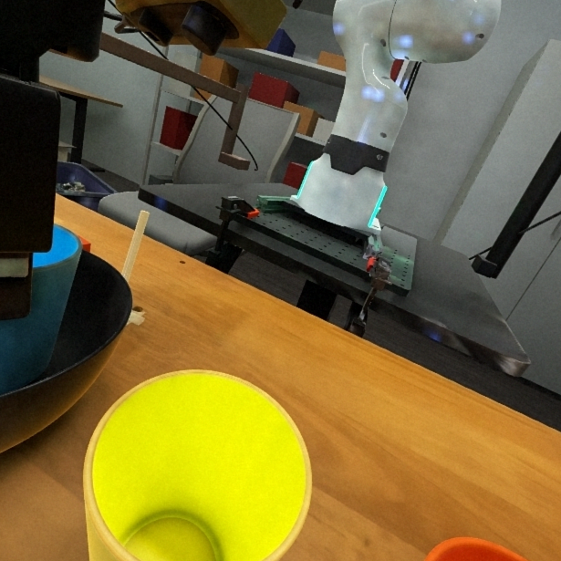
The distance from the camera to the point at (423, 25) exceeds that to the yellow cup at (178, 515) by 27.1cm.
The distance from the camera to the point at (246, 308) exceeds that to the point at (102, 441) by 26.9cm.
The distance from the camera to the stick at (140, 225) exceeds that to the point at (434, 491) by 3.7cm.
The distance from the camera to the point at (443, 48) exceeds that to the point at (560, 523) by 19.7cm.
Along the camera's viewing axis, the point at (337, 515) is 20.4cm out.
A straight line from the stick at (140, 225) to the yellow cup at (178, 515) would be 21.1cm long.
